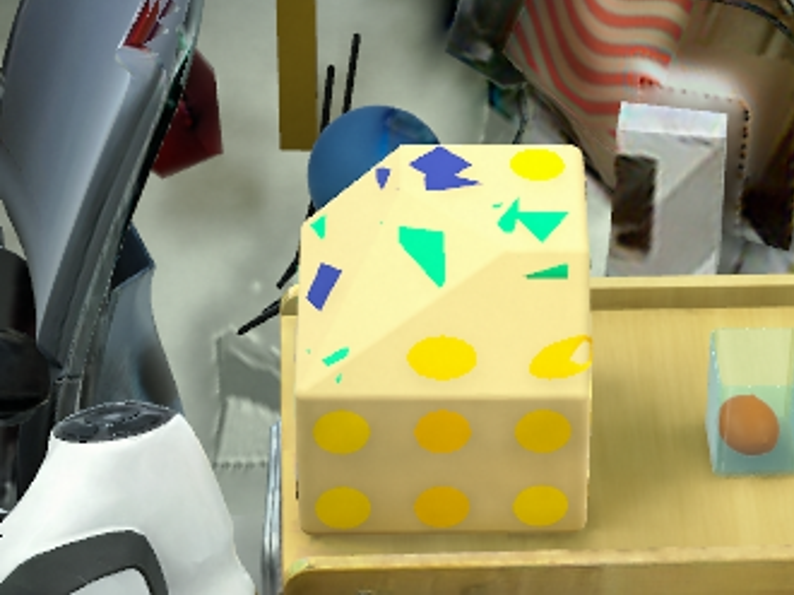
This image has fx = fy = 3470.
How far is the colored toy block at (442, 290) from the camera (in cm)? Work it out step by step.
Real size ≈ 24.5 cm
Endpoints: (442, 145), (442, 534)
Size in pixels = 534 − 145 = 389 px
Distance = focal length × real size ÷ size in pixels = 3470 × 24.5 ÷ 389 = 218.5 cm
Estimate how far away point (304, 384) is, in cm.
210.3
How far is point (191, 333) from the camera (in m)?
3.90
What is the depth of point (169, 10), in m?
2.60
